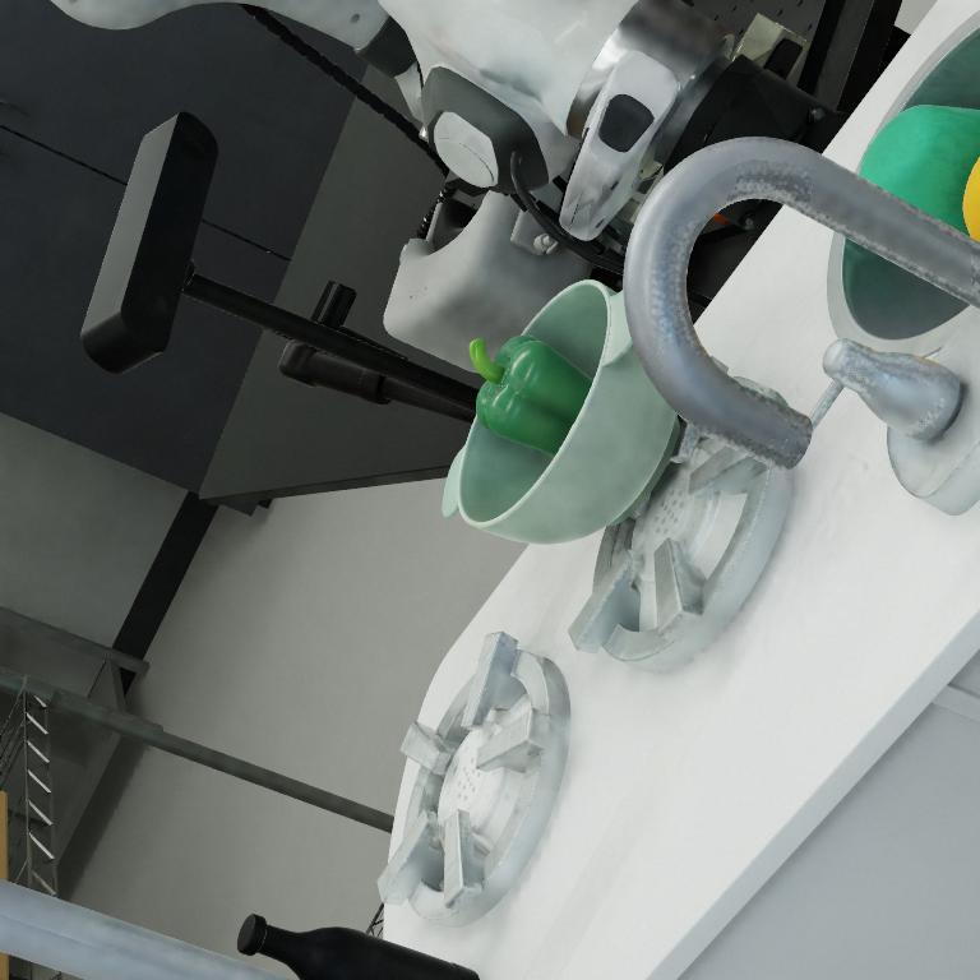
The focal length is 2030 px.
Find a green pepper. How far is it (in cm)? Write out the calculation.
Pixel: (528, 410)
Opposite edges: (496, 434), (542, 342)
Apparent size = √((542 − 496)² + (434 − 342)²) = 103 px
Actual size ≈ 4.5 cm
Depth = focal length × actual size / apparent size = 2030 × 4.5 / 103 = 88.7 cm
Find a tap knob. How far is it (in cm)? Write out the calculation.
Pixel: (887, 379)
Opposite edges: (829, 384), (958, 415)
Apparent size = √((958 − 829)² + (415 − 384)²) = 133 px
Actual size ≈ 4.7 cm
Depth = focal length × actual size / apparent size = 2030 × 4.7 / 133 = 71.7 cm
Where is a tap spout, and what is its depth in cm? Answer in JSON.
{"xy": [734, 403], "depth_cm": 62.9}
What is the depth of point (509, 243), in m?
1.315
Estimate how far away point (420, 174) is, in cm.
203.6
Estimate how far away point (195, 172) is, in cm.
108.5
